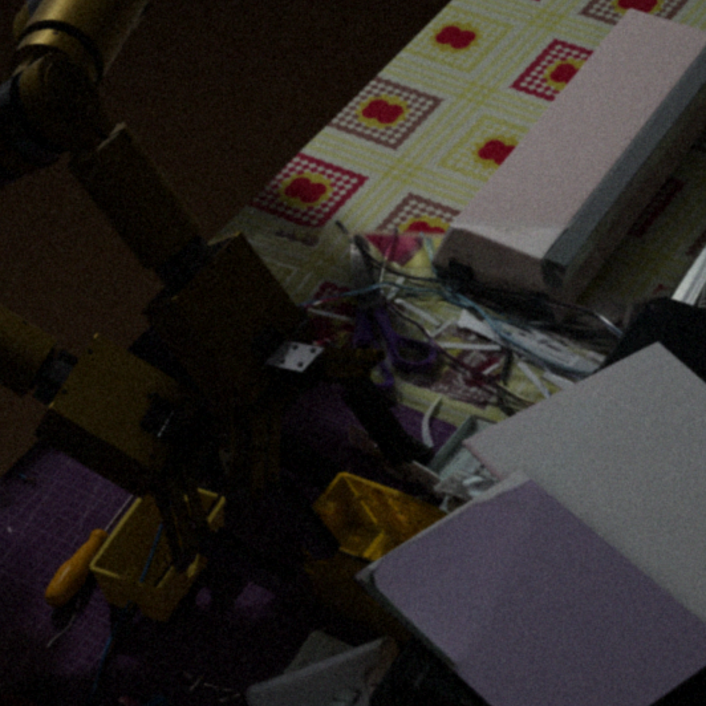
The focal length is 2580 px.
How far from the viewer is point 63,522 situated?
203.3 cm

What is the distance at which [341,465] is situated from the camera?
205.1cm

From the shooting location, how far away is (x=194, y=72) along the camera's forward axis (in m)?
3.671

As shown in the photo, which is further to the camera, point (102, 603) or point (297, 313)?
point (102, 603)

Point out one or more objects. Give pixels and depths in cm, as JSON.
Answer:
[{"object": "cover plate", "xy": [313, 693], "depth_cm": 186.3}, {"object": "lilac notebook", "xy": [567, 648], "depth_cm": 169.2}, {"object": "white machine", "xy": [596, 193], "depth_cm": 215.1}]

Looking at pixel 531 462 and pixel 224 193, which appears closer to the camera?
pixel 531 462

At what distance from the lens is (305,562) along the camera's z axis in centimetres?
198.0

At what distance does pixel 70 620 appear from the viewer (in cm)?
195.8

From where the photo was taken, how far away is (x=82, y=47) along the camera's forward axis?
1.827 metres

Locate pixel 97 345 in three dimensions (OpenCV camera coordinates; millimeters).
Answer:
(-189, -5, 1905)

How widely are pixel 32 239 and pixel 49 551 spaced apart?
1.472m

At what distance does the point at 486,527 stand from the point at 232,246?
26.5 centimetres

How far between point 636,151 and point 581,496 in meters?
0.477

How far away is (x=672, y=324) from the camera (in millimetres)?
1921

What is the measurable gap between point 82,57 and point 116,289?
153.9cm

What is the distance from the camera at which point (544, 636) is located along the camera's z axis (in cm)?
170.1

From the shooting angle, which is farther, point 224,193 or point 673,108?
point 224,193

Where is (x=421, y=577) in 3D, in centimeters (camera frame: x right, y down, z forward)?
(4.6, 15.3, 174.6)
